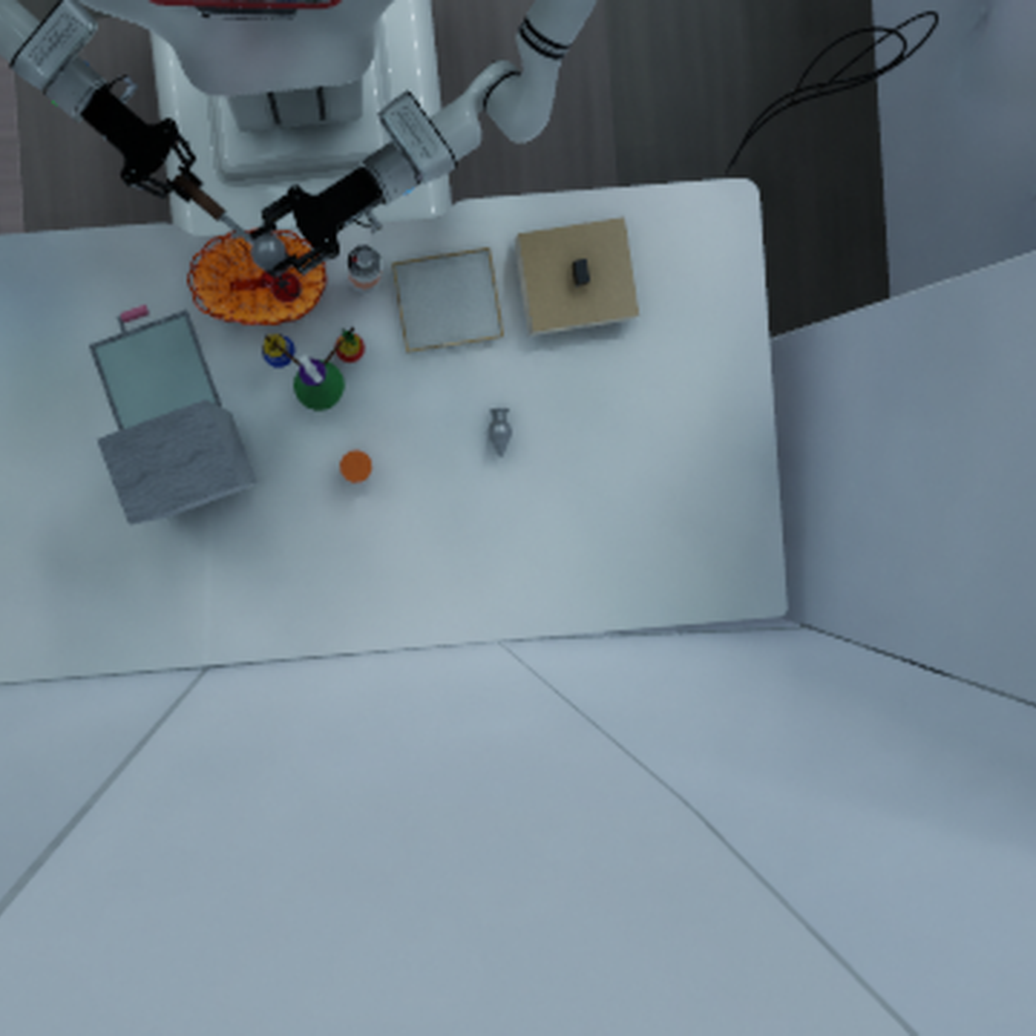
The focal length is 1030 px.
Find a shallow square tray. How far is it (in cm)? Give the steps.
Pixel: (464, 286)
Opposite edges: (400, 307), (497, 292)
Size in pixels = sqrt((497 - 400)^2 + (307 - 292)^2) = 98 px
True size: about 13.2 cm
Depth = focal length * true size / size in pixels = 1030 * 13.2 / 98 = 138.7 cm
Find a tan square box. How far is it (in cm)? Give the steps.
Pixel: (551, 269)
Opposite edges: (520, 285), (632, 267)
Size in pixels = sqrt((632 - 520)^2 + (285 - 267)^2) = 113 px
True size: about 14.7 cm
Depth = focal length * true size / size in pixels = 1030 * 14.7 / 113 = 134.0 cm
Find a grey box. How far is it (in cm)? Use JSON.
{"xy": [197, 447], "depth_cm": 117.2}
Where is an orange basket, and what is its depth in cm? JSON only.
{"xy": [214, 297], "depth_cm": 136.6}
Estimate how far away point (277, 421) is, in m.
1.39
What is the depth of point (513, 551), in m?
1.40
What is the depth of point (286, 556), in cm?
139.4
